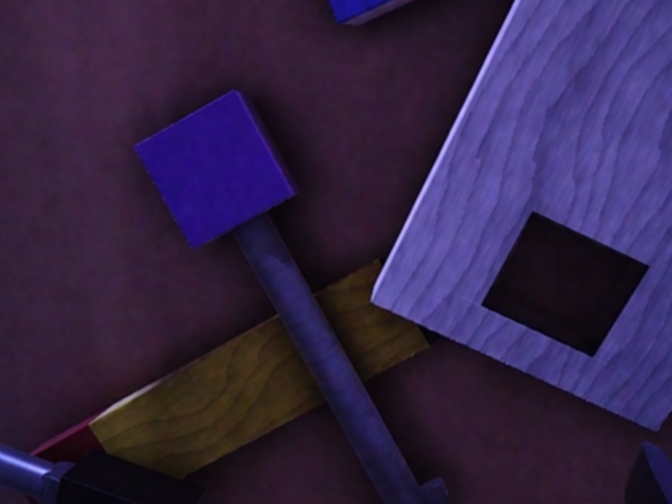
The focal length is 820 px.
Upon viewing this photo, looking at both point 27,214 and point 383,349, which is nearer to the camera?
point 383,349

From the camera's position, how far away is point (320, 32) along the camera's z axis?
0.657 feet

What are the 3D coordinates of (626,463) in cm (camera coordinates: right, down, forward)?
(7.4, 5.4, 20.3)

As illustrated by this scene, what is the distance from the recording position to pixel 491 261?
17.4 centimetres

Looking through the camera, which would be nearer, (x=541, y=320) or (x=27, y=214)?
(x=541, y=320)

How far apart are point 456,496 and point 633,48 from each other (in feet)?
0.413

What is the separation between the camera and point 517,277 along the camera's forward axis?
0.200 meters

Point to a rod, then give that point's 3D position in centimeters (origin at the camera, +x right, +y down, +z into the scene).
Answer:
(224, 184), at (-2.6, -1.6, 19.6)

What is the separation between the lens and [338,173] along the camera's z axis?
0.680 feet

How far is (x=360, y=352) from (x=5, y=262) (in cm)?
11.0

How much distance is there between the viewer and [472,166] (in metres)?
0.168

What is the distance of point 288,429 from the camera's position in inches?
9.03

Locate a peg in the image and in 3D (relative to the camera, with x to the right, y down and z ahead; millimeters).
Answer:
[89,490], at (-64, 62, 212)

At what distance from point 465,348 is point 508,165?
2.36 inches

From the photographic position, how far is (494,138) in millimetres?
165

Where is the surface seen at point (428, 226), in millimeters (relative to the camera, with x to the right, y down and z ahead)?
(20, -6, 173)

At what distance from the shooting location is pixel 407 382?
21.6 cm

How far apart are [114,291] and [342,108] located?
0.281 feet

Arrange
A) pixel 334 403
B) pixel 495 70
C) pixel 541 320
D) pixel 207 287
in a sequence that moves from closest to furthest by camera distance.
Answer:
pixel 495 70
pixel 541 320
pixel 334 403
pixel 207 287
